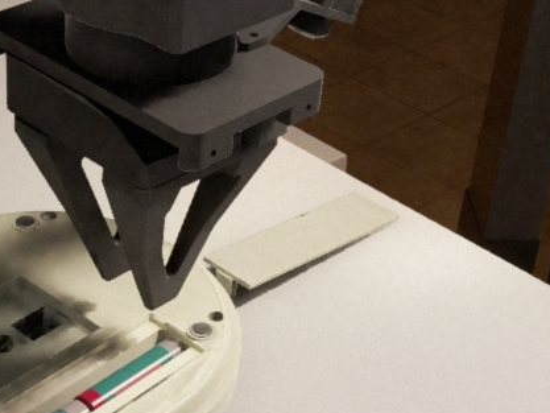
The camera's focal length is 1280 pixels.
The straight-line distance between the spot at (119, 180) and the battery cover at (307, 240) is 20.3 centimetres.
The distance between the lens and the spot at (326, 392) is 52.0 centimetres.
The depth of the battery cover at (307, 240) is 59.5 centimetres.
From the viewpoint of this photo, the spot at (199, 153) is 38.3 centimetres away.
